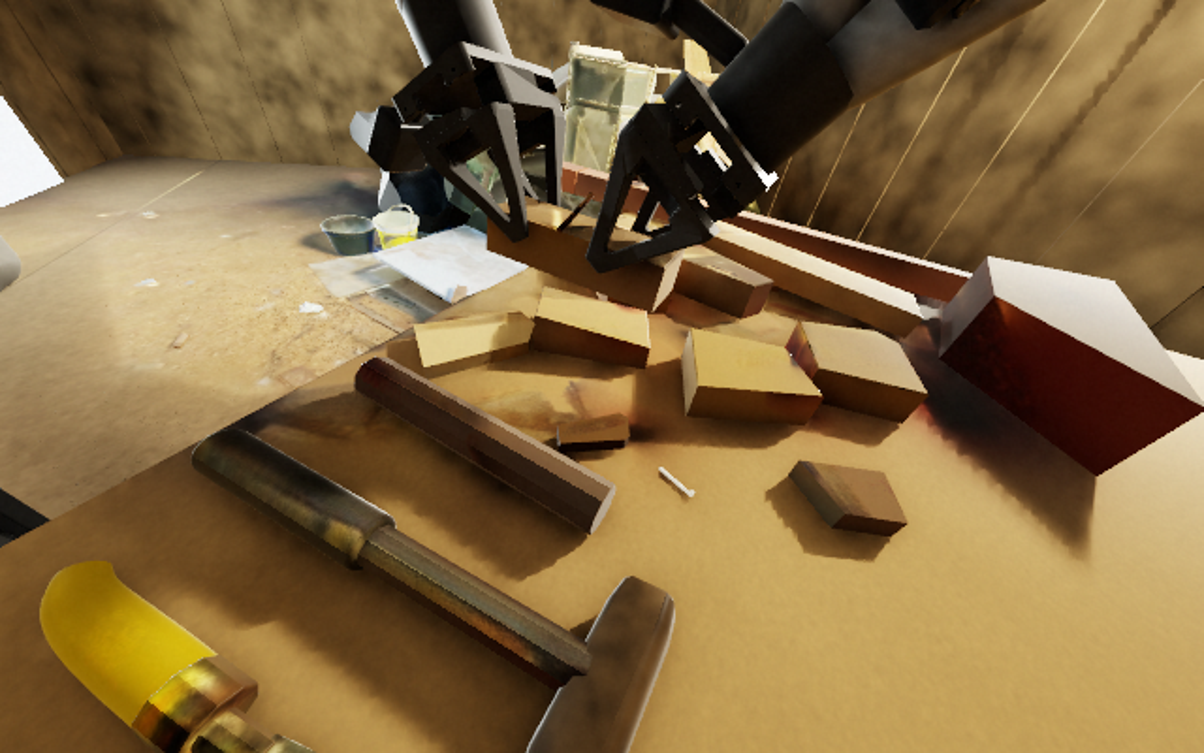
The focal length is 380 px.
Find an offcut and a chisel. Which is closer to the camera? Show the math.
Offcut: pixel (851, 486), depth: about 28.4 cm
Chisel: pixel (138, 676), depth: about 15.3 cm
Compare the depths: 15.3 < 28.4
Closer to the camera: chisel
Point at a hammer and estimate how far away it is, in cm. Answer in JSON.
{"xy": [318, 509], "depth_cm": 21.0}
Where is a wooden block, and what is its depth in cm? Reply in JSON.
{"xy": [855, 366], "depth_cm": 37.2}
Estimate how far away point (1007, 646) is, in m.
0.23
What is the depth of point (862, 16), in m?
0.16
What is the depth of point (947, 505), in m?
0.31
